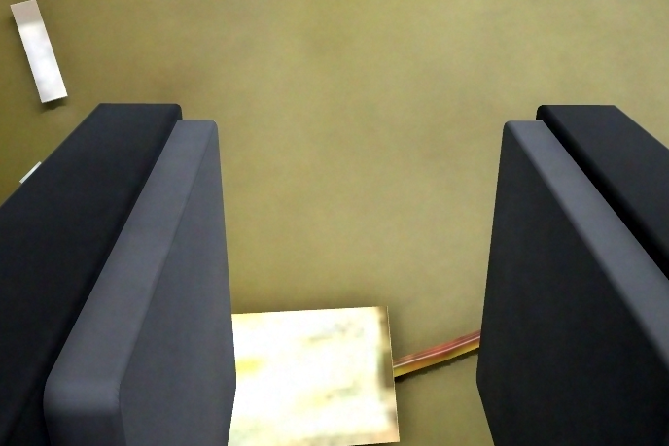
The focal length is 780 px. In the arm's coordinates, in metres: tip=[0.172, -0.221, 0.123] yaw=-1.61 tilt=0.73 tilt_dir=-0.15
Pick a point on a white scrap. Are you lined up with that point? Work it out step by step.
White scrap: pixel (35, 30)
Spot straight below the gripper: (305, 351)
Gap right in the picture ≈ -0.047 m
Gap up in the picture ≈ 0.057 m
Picture right, in the arm's axes = (cos(yaw), sin(yaw)) = (cos(-1.61), sin(-1.61)) = (-0.039, -0.999)
Picture up, in the arm's axes = (-sin(yaw), cos(yaw)) = (0.999, -0.039)
Move = gap right · picture right + gap up · picture up = -0.047 · (-0.039, -0.999) + 0.057 · (0.999, -0.039) = (0.059, 0.045) m
Target = tip + move = (0.172, -0.221) + (0.059, 0.045) = (0.231, -0.176) m
Distance to move = √(0.059² + 0.045²) = 0.074 m
Lined up (within 0.02 m)? 0.074 ≥ 0.02, so no
